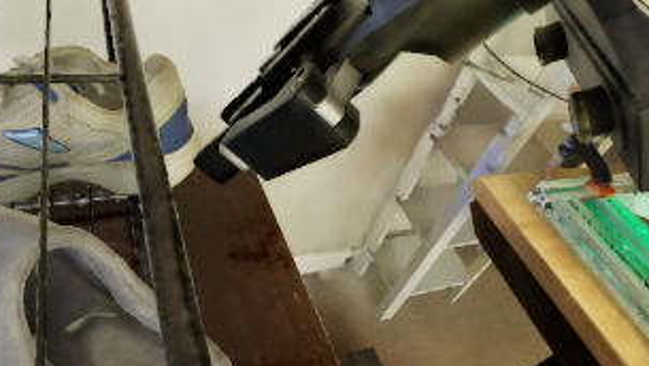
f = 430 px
range to the black metal shoe rack seen at [167, 264] (centimetres): 12.6
Euclidean the black metal shoe rack seen at [167, 264]–pixel [324, 24] (centimetres): 11.1
far object pixel [305, 330] vs pixel [324, 24]: pixel [305, 330]
camera range to pixel [62, 360] (centimetres): 22.5
